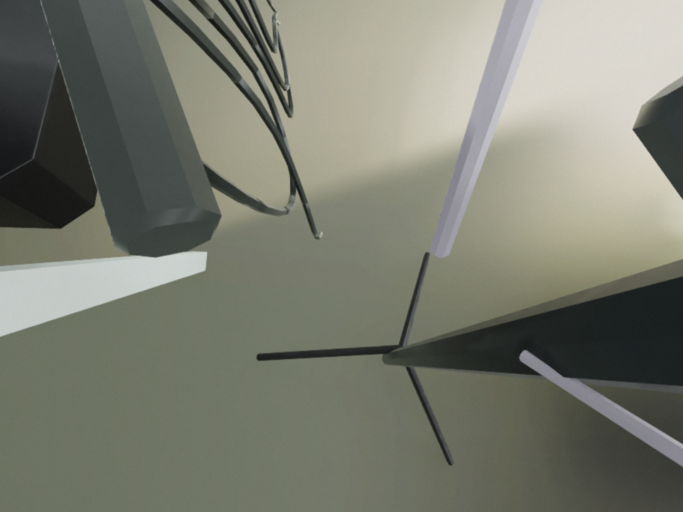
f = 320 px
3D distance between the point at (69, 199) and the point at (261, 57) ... 0.837 meters.
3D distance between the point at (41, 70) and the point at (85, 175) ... 0.213 meters.
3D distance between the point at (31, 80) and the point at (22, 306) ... 0.670 meters.
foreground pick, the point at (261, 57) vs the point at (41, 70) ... The point at (261, 57).
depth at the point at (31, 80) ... 0.670 meters.
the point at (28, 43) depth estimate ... 0.692 meters.
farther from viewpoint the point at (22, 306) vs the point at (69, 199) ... The point at (69, 199).
